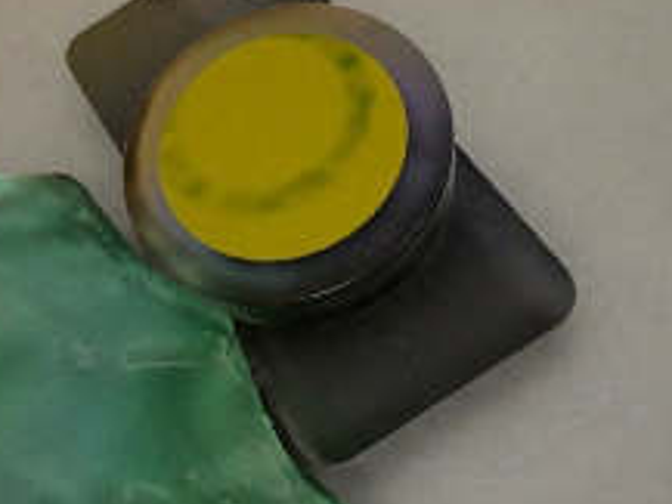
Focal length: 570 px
(1) what depth is the surface at 258,431 at
No need to be exact.
Solution: 11 cm
(2) Could you tell me how far apart the black rectangular block at pixel 441,344 and the yellow-topped tape roll at pixel 314,214 really are? No need to be exact.
Solution: 4 cm
(3) Estimate how far from the lens the yellow-topped tape roll at pixel 314,214 is. No need to be exact.
Solution: 11 cm
(4) How far off is the surface at 351,341 from whoever took this picture? No need to be exact.
Solution: 11 cm
(5) What's the range from the camera to the surface at 78,394? No need to be exact.
Solution: 11 cm
(6) From where this photo was taken, how far away is the black rectangular block at pixel 441,344? No need to be exact.
Solution: 11 cm
(7) So how far away from us is the surface at 379,193 in this picture? No need to be exact.
Solution: 10 cm
